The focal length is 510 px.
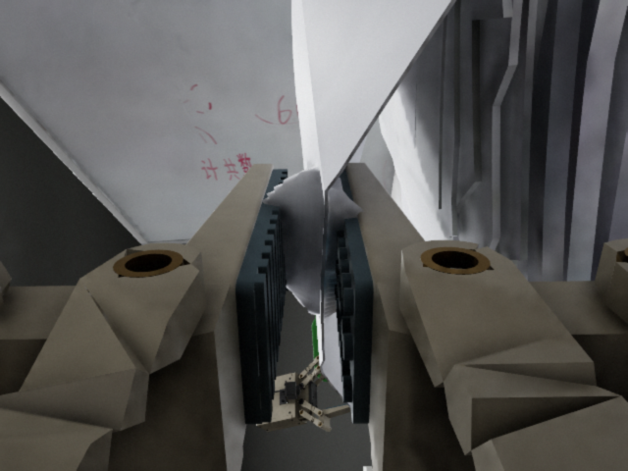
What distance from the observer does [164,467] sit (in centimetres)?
4.7

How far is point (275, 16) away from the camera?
0.54 meters

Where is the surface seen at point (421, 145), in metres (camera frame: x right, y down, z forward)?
(0.042, -0.035, 0.199)

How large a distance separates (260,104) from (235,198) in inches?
24.36

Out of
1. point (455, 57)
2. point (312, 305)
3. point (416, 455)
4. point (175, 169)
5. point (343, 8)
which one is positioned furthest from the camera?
point (175, 169)

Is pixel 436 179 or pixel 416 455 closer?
pixel 416 455

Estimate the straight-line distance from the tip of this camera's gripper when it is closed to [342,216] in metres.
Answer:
0.03

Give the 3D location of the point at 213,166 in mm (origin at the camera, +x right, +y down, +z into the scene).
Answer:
(-158, -109, 807)

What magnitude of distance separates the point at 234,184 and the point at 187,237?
24.2 centimetres

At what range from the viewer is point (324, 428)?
0.85m

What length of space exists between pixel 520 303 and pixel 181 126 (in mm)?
719

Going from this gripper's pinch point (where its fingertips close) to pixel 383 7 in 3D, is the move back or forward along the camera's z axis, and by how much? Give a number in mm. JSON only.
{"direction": "back", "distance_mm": 42}

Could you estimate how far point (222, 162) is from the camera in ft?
2.62

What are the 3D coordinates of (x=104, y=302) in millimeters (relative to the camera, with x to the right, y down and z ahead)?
(-16, 5, 39)

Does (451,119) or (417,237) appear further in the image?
(451,119)

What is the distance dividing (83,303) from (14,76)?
0.69 m

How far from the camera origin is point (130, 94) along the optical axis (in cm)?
64.7

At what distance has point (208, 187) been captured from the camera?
868 millimetres

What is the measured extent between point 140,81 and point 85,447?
0.67 metres

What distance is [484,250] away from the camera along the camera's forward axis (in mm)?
47

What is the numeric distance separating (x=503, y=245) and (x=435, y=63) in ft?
0.21

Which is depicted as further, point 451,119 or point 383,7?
point 451,119

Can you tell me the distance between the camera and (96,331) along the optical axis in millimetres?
36

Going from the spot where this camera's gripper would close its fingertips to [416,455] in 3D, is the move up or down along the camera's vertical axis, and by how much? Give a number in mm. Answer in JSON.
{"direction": "down", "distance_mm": 24}

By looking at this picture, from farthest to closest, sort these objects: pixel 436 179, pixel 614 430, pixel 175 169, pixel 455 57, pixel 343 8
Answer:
pixel 175 169 > pixel 436 179 > pixel 455 57 > pixel 343 8 > pixel 614 430

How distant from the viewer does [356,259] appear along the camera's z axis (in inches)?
2.40

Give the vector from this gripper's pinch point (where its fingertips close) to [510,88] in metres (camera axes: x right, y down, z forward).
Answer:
(0.047, -0.030, 0.013)
